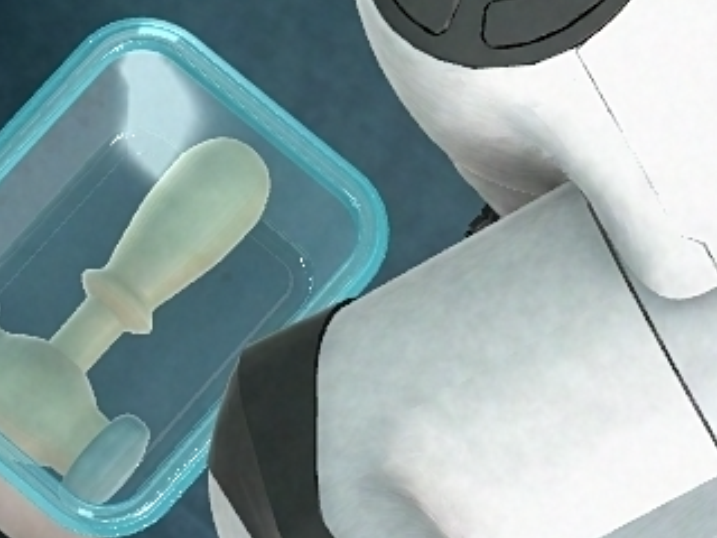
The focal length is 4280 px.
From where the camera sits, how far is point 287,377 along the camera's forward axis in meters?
0.964

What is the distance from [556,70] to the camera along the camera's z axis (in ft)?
3.034

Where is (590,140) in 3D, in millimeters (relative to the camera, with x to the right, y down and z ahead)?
(51, -28, 931)

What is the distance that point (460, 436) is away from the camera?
0.943 m

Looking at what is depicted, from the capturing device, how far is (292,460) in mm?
946

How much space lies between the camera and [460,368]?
0.948m

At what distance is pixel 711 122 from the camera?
3.061 ft

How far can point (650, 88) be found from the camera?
0.929 m

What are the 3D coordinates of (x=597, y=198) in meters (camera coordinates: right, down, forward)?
(0.052, -0.016, 0.939)

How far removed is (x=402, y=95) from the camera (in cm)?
97.8

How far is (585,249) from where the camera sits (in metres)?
0.952
